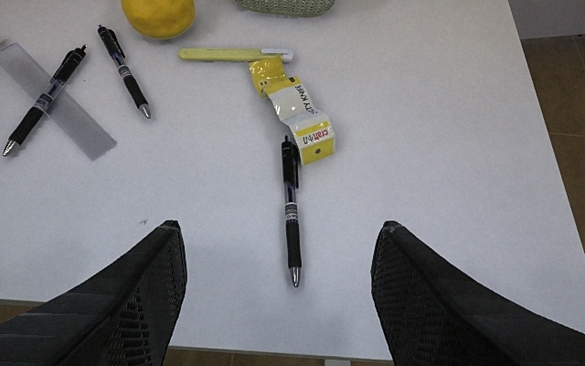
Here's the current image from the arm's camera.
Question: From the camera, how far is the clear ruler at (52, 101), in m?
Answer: 0.390

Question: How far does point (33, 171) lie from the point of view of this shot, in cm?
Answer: 36.6

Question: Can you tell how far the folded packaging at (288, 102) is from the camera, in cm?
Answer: 38.9

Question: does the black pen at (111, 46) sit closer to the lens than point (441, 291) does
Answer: Nope.

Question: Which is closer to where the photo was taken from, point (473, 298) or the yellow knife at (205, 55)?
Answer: point (473, 298)

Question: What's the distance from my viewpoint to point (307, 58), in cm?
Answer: 45.2

